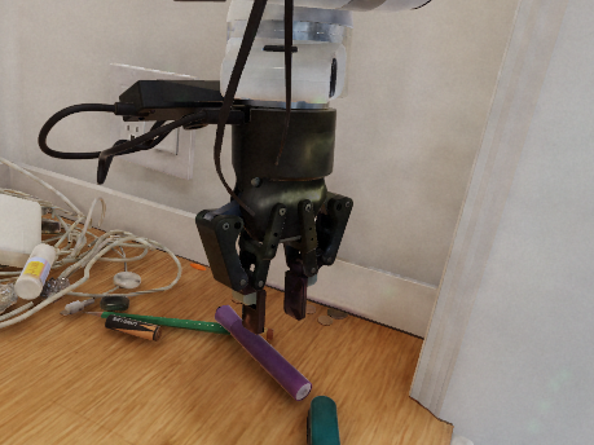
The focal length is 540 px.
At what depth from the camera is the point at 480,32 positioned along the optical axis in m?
0.454

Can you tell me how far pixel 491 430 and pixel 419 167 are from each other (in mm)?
227

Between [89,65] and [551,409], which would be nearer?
[551,409]

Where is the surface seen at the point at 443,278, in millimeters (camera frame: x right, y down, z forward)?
(110, 43, 417)

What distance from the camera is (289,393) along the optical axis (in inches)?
16.96

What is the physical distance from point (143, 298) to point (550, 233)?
1.216 ft

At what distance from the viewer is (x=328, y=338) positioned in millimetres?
523

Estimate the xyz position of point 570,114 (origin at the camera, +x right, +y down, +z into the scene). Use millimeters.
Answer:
(165, -65, 341)

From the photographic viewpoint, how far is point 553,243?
366 mm

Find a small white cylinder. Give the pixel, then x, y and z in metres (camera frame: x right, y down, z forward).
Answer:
[36, 281], at (-0.235, 0.053, 0.478)

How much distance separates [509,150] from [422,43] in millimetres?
155

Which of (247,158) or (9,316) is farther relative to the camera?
(9,316)

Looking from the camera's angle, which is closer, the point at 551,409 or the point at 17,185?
the point at 551,409

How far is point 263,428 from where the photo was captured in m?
0.399

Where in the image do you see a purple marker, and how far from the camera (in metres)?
[278, 364], 0.441 metres

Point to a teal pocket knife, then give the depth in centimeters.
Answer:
(324, 408), 40.6 centimeters

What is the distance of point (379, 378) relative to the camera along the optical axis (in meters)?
0.477

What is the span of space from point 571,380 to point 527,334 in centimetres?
4.3

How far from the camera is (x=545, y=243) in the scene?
0.368 m

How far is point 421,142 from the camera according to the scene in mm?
498
